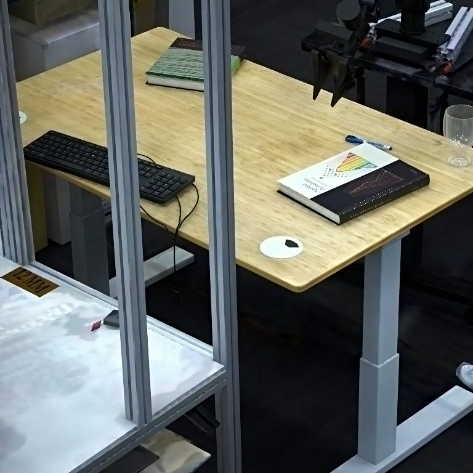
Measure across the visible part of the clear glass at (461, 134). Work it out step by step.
Actual span ≈ 14.8 cm
Edges: (461, 104), (461, 167)
Span in pixels = 167 − 104 = 63 px
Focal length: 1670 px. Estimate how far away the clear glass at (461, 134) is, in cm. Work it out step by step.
Depth = focal length × actual span / span in pixels = 1670 × 14.8 / 63 = 392.3 cm
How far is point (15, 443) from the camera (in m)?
3.04
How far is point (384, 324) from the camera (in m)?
3.89
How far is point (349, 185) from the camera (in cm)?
380.2
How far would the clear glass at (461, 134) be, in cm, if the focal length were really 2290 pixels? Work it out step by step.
Depth = focal length × actual span / span in pixels = 2290 × 14.8 / 63 = 538.0 cm
